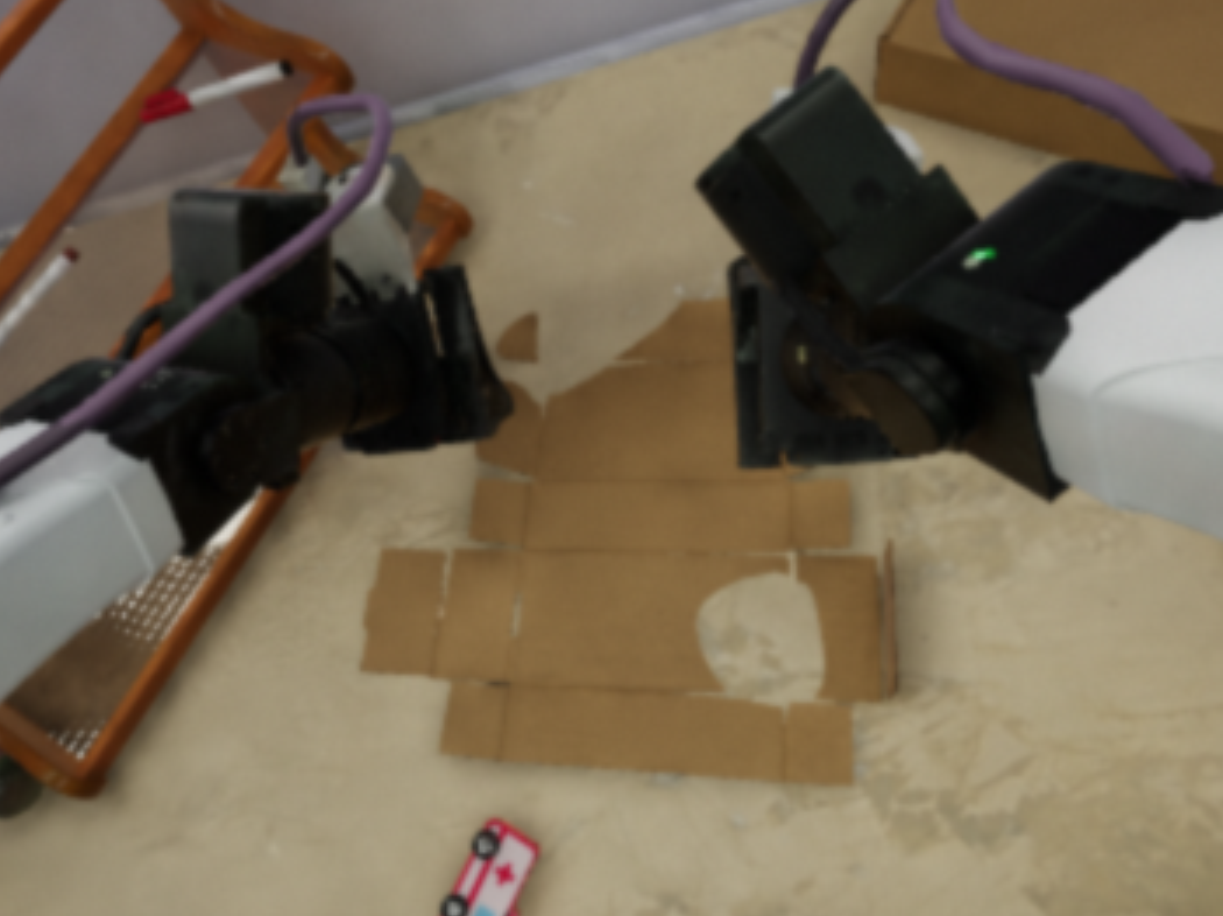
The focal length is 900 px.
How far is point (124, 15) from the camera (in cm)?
67.2
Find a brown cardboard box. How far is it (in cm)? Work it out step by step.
Location: (616, 487)
Opposite edges: (615, 768), (648, 335)
Size in the image = √((648 - 615)² + (768 - 335)²) = 434 px
Real size ≈ 30.0 cm
Distance = focal length · real size / size in the image = 900 · 30.0 / 434 = 62.2 cm
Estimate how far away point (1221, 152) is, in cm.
56.6
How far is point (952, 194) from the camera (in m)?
0.292
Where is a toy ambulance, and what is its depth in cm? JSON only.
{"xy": [476, 914], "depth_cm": 52.3}
